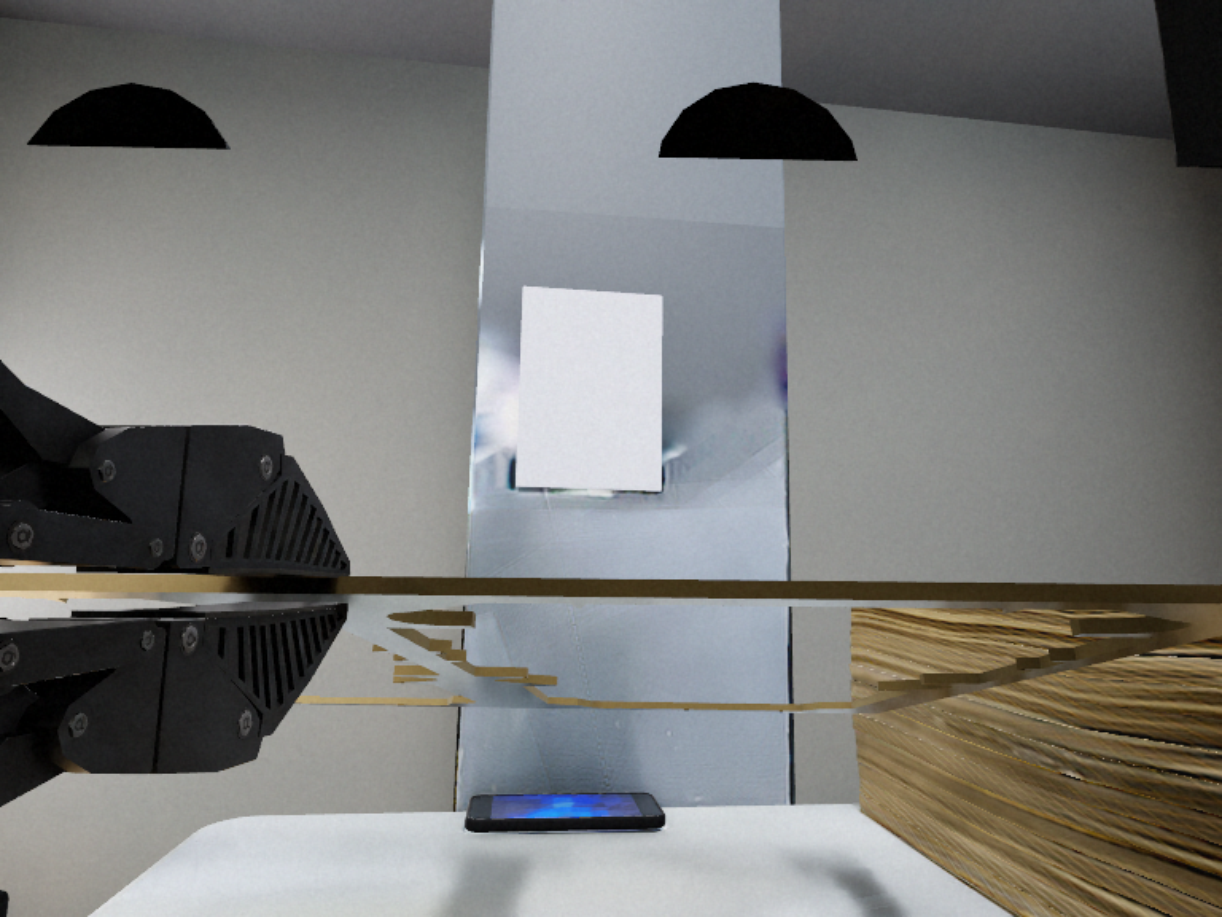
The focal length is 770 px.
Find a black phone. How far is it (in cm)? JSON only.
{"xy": [540, 811], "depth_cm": 67.3}
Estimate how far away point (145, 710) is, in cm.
12.0
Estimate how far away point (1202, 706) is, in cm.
36.8
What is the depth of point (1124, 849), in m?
0.416
